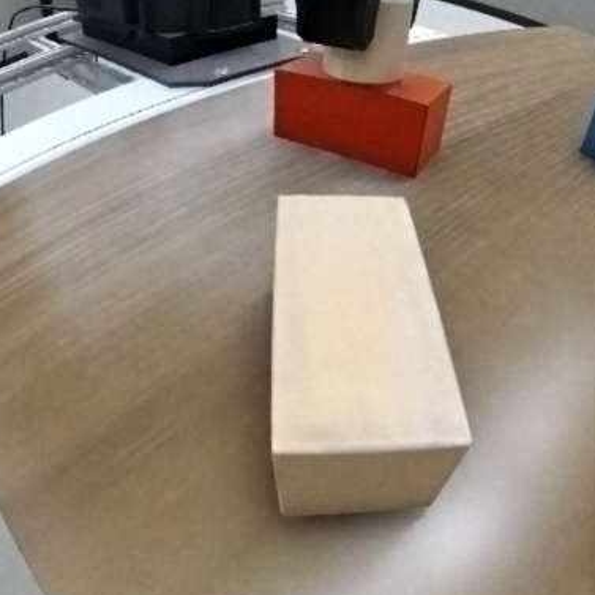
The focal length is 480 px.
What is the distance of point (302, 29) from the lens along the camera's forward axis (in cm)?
13.3

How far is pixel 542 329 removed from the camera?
0.374ft

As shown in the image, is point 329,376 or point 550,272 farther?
point 550,272

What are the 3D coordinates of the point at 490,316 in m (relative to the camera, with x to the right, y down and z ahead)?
(0.050, 0.005, 0.117)

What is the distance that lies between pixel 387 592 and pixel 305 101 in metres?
0.157

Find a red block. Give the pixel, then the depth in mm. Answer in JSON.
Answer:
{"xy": [411, 109], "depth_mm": 146}

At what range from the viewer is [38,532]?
7.9cm

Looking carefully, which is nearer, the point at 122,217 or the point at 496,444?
the point at 496,444

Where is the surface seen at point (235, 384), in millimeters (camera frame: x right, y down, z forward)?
(-14, 19, 104)

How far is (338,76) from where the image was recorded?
5.98 inches

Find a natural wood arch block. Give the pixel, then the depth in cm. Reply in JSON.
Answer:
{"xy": [360, 352], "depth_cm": 7.4}

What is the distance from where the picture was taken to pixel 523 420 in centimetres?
9.5

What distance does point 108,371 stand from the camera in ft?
0.349

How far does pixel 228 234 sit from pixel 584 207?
131mm

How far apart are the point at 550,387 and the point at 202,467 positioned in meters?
0.082

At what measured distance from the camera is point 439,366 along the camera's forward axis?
72 mm

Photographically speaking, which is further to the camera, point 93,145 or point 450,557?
point 93,145

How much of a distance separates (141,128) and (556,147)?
0.618ft

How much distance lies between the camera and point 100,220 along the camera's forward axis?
0.148 metres
